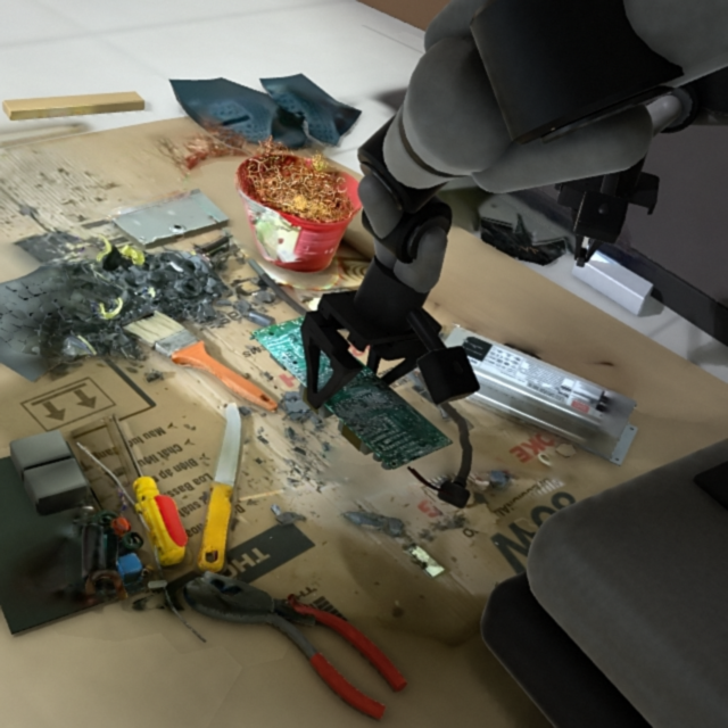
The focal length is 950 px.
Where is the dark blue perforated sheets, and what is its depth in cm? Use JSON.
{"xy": [228, 99], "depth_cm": 149.8}
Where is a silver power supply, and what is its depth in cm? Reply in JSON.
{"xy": [585, 416], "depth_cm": 102.1}
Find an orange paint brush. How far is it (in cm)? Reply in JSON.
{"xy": [168, 332], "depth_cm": 105.8}
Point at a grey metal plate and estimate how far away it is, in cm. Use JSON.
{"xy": [197, 217], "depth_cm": 128.3}
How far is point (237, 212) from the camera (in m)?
1.33
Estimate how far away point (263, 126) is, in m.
1.48
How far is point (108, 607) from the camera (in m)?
0.77
